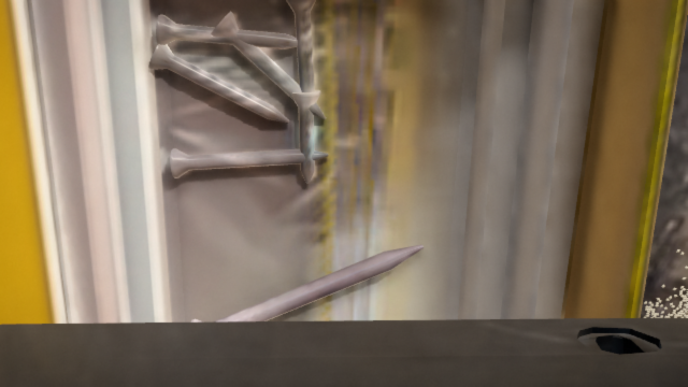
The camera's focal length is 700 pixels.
[INFO] the long screw located at 356,270 depth value (cm): 12
[INFO] distance between pixel 67,43 and the long screw located at 356,270 (cm): 6
[INFO] pixel 67,43 camera depth (cm): 10
